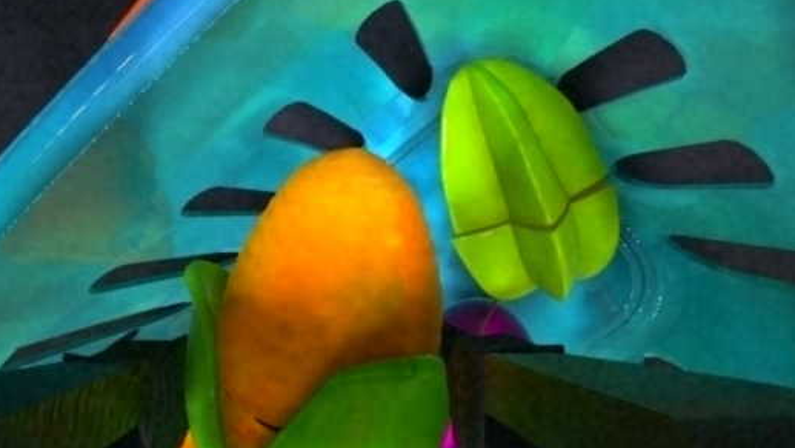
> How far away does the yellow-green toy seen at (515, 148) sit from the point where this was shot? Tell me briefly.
About 16.8 cm.
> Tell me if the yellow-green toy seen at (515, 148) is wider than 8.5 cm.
no
